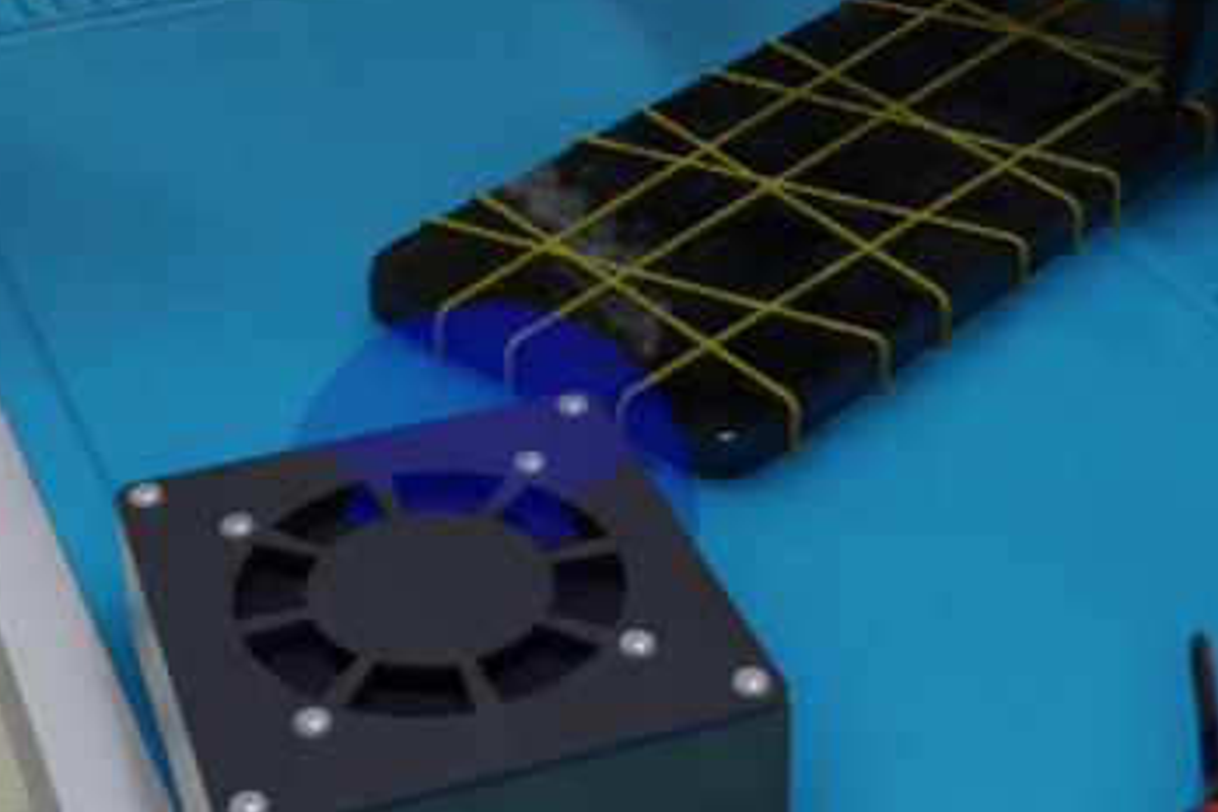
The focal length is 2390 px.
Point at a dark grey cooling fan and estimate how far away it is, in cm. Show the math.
Pixel: (498, 481)
Endpoints: (154, 720), (706, 562)
Span in pixels = √((706 − 154)² + (720 − 562)²) = 574 px
Actual span ≈ 6.4 cm
Depth = focal length × actual span / span in pixels = 2390 × 6.4 / 574 = 26.6 cm
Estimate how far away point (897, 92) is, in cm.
41.2
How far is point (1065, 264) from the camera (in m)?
0.376
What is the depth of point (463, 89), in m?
0.439
